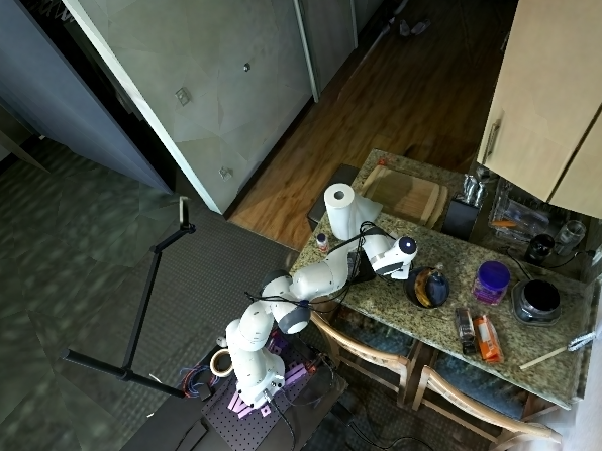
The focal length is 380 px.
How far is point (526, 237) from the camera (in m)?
1.811
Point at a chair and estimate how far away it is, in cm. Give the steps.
Pixel: (369, 343)
Opposite edges: (320, 331), (411, 373)
Size in the image = √((411 − 320)² + (373 − 331)²) = 100 px
Physical size ≈ 47.9 cm
Depth = focal length × physical size ÷ size in the image = 380 × 47.9 ÷ 100 = 182.0 cm
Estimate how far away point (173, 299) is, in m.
2.865
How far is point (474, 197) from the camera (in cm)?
184.4
